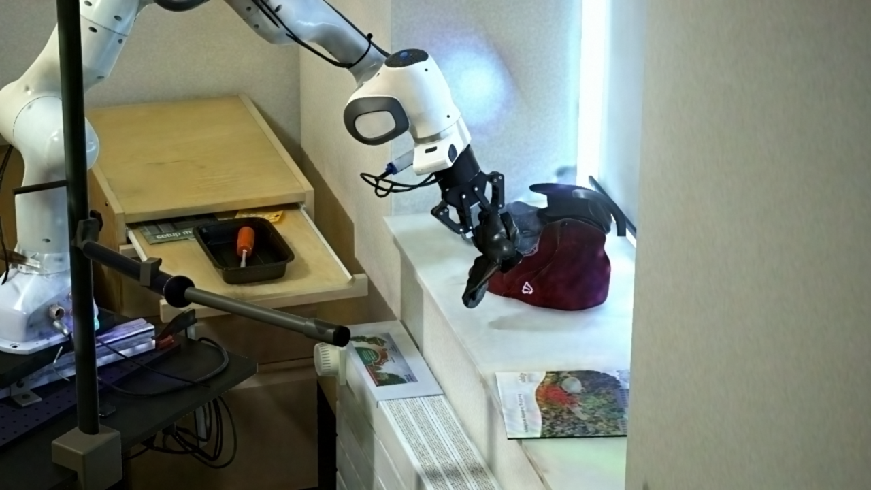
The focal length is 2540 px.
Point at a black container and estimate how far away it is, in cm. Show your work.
Position in the image: (279, 254)
Edge pixels: (206, 256), (287, 244)
Apparent size = sqrt((287 - 206)**2 + (256 - 244)**2) = 82 px
Real size ~ 15.5 cm
Distance from the camera = focal length * real size / apparent size = 2540 * 15.5 / 82 = 480.1 cm
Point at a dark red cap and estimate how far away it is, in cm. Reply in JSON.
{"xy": [576, 270], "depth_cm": 435.6}
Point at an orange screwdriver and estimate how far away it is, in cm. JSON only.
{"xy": [243, 235], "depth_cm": 474.1}
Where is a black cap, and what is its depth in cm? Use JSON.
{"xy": [579, 209], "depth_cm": 458.8}
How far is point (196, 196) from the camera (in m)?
4.90
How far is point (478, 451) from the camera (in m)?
4.25
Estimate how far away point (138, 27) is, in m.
5.26
